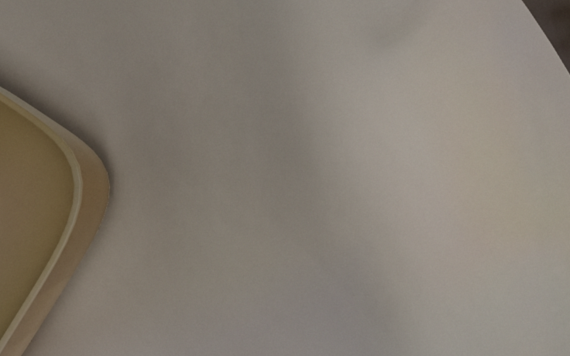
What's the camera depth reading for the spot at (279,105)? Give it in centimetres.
25.9 cm

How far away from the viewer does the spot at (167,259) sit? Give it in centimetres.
26.4 cm

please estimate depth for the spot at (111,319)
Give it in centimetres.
26.7 cm

